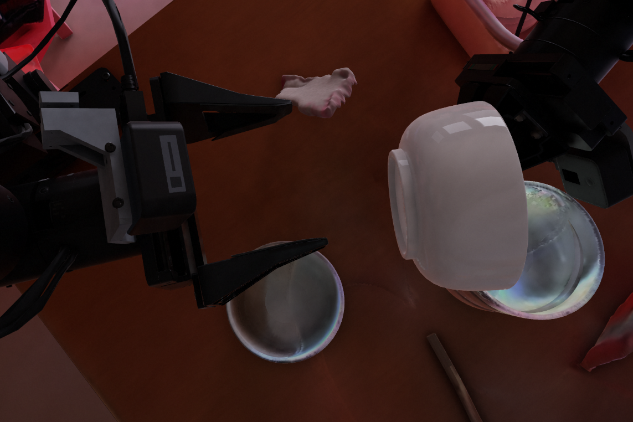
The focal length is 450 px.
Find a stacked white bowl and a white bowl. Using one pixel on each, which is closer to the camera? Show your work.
Stacked white bowl: at (546, 263), depth: about 41.1 cm
White bowl: at (436, 220), depth: about 23.6 cm
Compare the depths: 23.6 < 41.1
Answer: white bowl
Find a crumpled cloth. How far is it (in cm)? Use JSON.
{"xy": [304, 91], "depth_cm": 48.3}
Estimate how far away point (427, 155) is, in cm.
24.3
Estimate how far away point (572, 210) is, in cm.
38.7
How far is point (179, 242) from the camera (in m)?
0.281
